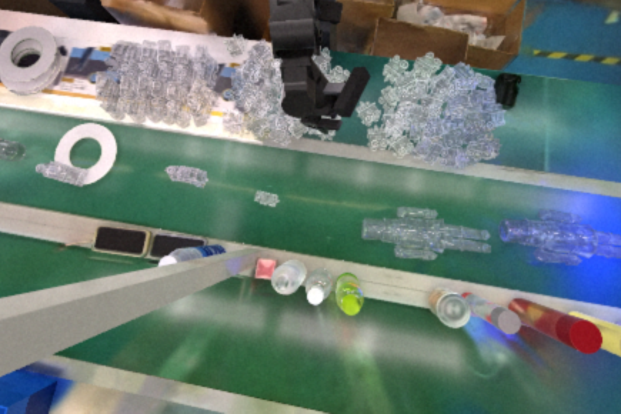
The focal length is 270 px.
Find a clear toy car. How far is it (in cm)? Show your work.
Location: (494, 120)
Edge pixels: (493, 98), (493, 128)
Apparent size = 128 - 98 = 30 px
Real size ≈ 7.7 cm
Distance from the camera = focal length · real size / apparent size = 270 · 7.7 / 30 = 69.3 cm
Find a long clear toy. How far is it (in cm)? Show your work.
Location: (397, 230)
Edge pixels: (361, 233), (489, 233)
Apparent size = 489 - 361 = 128 px
Real size ≈ 32.6 cm
Distance from the camera = focal length · real size / apparent size = 270 · 32.6 / 128 = 68.8 cm
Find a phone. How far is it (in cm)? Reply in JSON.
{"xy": [132, 240], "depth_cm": 78.1}
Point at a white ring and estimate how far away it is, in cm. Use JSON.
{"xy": [99, 172], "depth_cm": 82.6}
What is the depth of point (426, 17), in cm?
139.0
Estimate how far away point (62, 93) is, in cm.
88.3
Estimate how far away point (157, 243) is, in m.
0.780
